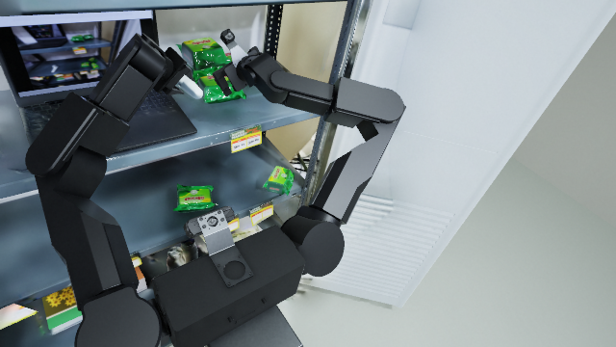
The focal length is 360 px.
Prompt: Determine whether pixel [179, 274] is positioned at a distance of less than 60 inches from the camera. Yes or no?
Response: yes

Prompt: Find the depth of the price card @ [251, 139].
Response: 42.2 inches

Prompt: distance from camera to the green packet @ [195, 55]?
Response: 42.3 inches

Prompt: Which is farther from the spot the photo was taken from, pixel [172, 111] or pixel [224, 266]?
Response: pixel [172, 111]

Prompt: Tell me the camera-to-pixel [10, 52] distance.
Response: 32.3 inches

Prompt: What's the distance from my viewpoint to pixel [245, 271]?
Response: 25.9 inches

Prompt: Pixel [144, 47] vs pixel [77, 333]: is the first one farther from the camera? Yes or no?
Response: yes

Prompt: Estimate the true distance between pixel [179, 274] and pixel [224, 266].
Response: 3.1 inches

